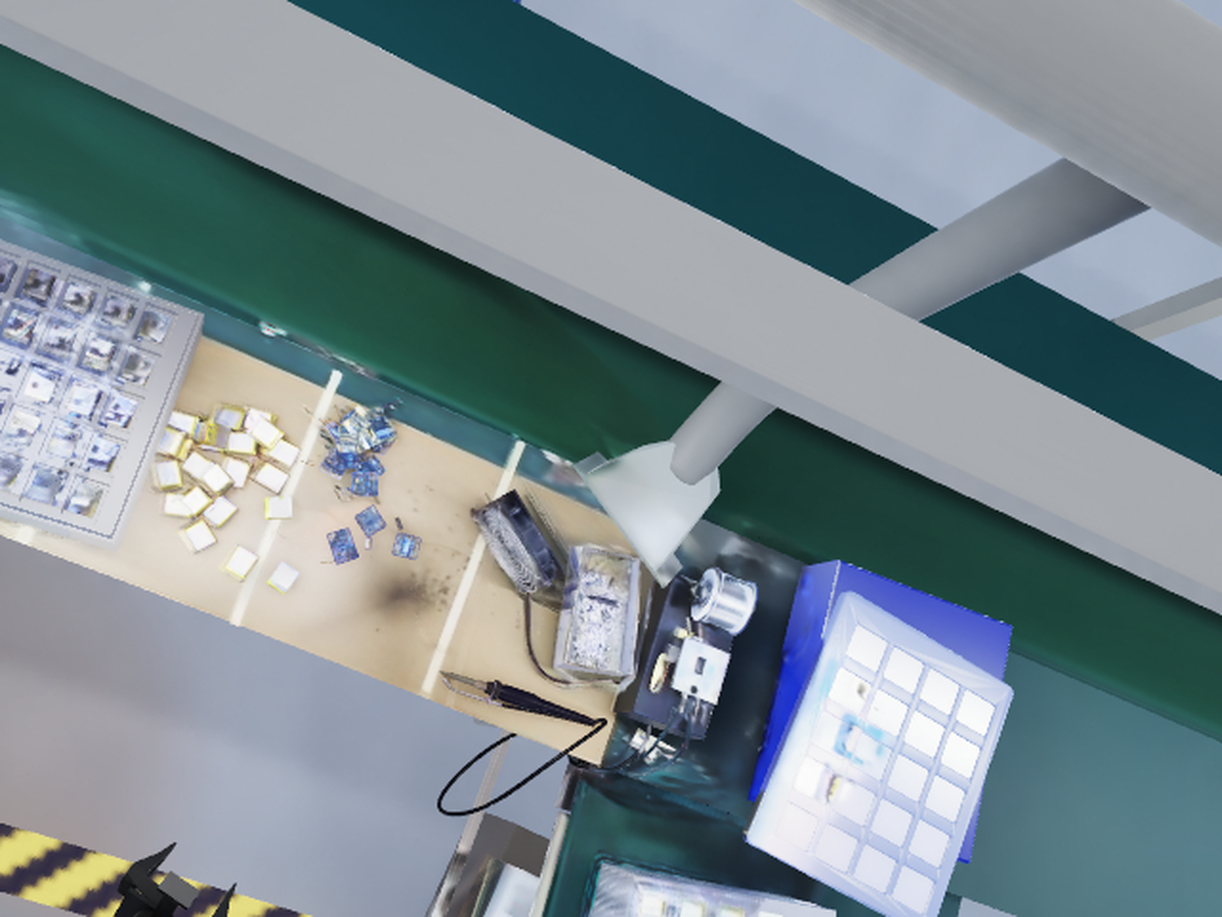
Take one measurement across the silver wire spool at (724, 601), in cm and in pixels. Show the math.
Real size ≈ 6.4 cm
Edge pixels: (715, 624), (734, 576)
Size in the image = √((734 - 715)² + (624 - 576)²) = 52 px
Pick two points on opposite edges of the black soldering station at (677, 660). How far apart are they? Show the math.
Real size ≈ 18.9 cm
Edge pixels: (657, 727), (701, 586)
Size in the image = √((701 - 657)² + (727 - 586)²) = 148 px
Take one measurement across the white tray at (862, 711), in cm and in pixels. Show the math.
Real size ≈ 35.1 cm
Edge pixels: (834, 888), (935, 640)
Size in the image = √((935 - 834)² + (888 - 640)²) = 268 px
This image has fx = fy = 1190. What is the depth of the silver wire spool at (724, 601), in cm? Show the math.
Depth = focal length × real size / size in the image = 1190 × 6.4 / 52 = 146.5 cm
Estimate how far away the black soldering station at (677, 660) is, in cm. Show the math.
Depth = focal length × real size / size in the image = 1190 × 18.9 / 148 = 152.0 cm
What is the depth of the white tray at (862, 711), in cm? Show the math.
Depth = focal length × real size / size in the image = 1190 × 35.1 / 268 = 155.9 cm
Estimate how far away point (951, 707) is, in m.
1.595
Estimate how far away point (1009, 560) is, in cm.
181.8
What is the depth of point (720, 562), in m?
1.645
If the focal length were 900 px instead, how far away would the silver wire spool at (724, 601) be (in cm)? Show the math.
Depth = focal length × real size / size in the image = 900 × 6.4 / 52 = 110.8 cm
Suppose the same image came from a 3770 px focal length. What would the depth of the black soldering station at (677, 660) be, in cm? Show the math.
Depth = focal length × real size / size in the image = 3770 × 18.9 / 148 = 481.4 cm
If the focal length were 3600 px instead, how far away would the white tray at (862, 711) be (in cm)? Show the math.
Depth = focal length × real size / size in the image = 3600 × 35.1 / 268 = 471.5 cm
